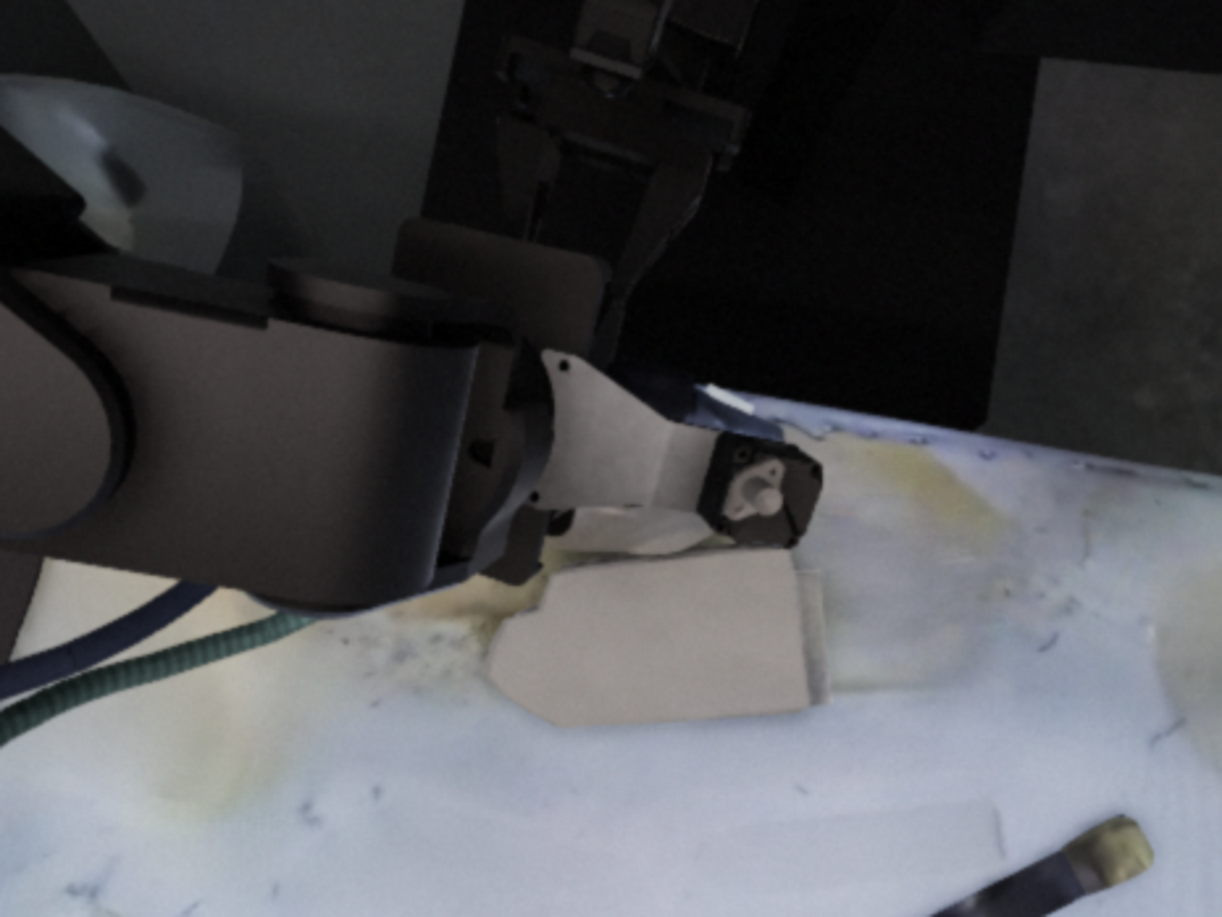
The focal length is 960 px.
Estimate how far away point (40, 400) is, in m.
0.177
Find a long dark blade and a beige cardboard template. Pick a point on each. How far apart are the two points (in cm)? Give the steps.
Long dark blade: pixel (1013, 907), depth: about 45.1 cm
Beige cardboard template: pixel (626, 624), depth: about 46.9 cm
Difference in the image plane: about 22.2 cm
Depth difference = 46.9 - 45.1 = 1.8 cm
Distance = sqrt(difference in the image plane^2 + depth difference^2) = sqrt(22.2^2 + 1.8^2) = 22.3 cm
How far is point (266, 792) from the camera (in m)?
0.473
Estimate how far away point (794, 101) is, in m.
0.840
